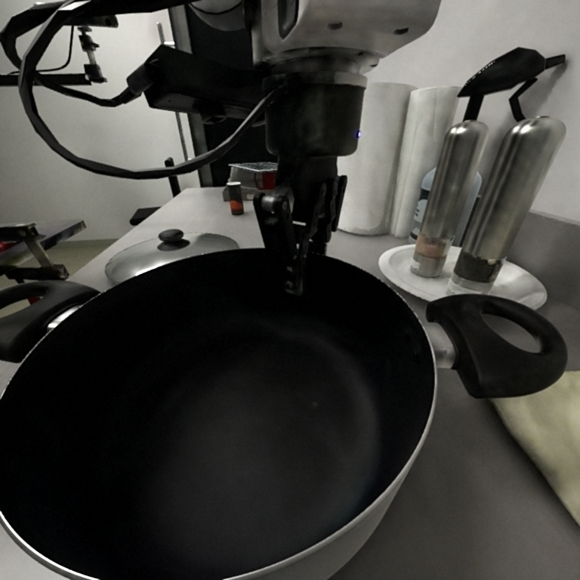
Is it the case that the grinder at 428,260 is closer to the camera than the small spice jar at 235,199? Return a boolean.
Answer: True
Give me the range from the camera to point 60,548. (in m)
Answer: 0.098 m
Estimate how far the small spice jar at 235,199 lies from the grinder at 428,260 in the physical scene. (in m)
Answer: 0.567 m
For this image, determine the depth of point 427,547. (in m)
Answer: 0.148 m
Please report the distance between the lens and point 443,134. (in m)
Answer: 0.473 m
